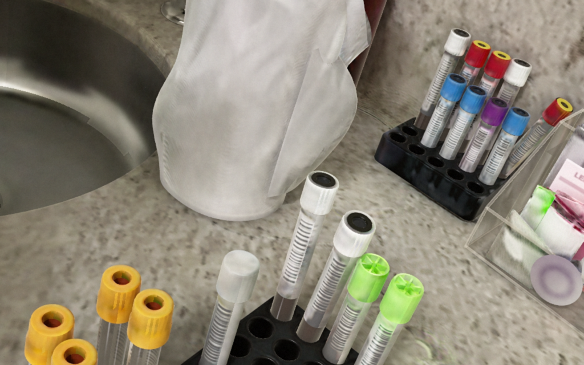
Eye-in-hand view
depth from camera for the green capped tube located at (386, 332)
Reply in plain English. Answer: Relative to the camera, the green capped tube located at (386, 332) sits at a depth of 32.5 cm.
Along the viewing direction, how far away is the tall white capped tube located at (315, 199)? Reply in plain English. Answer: The distance from the camera to the tall white capped tube located at (315, 199) is 32.8 cm.
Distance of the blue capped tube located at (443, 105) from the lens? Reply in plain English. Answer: The depth of the blue capped tube located at (443, 105) is 52.7 cm.
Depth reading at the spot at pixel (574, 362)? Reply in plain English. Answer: The spot at pixel (574, 362) has a depth from the camera of 43.4 cm.
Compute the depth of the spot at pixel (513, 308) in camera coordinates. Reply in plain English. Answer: The depth of the spot at pixel (513, 308) is 45.9 cm.
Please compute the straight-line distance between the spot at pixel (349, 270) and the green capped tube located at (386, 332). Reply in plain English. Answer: A string stretched from the spot at pixel (349, 270) to the green capped tube located at (386, 332) would measure 3.3 cm.
